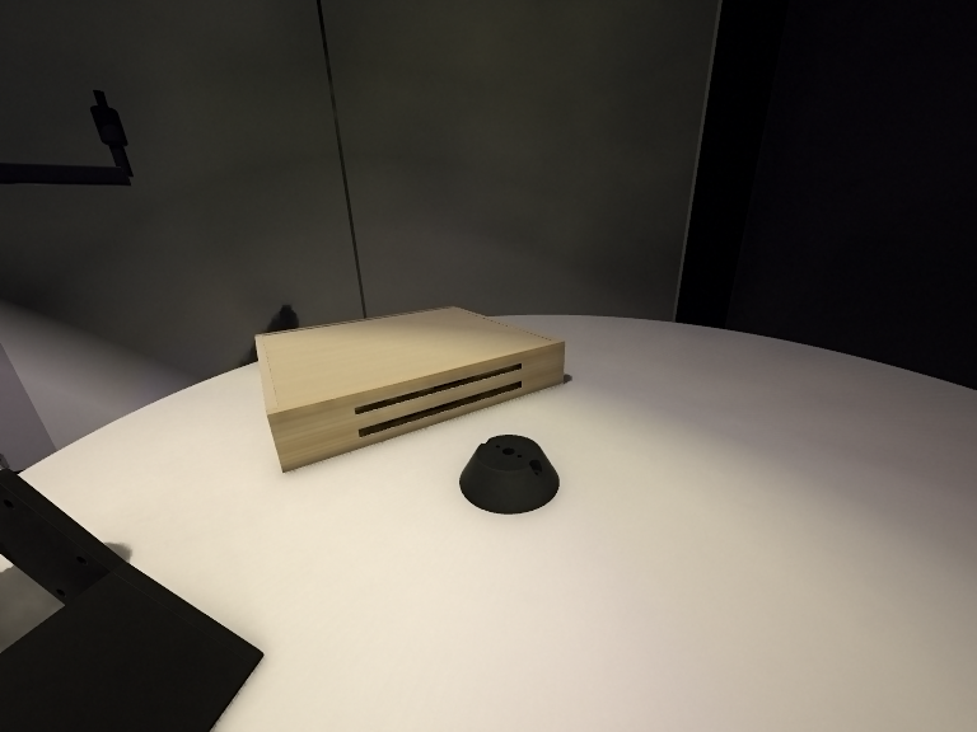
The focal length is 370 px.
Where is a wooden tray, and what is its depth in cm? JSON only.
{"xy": [365, 351], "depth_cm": 40.9}
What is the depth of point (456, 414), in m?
0.36
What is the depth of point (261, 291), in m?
1.06
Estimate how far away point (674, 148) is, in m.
0.98
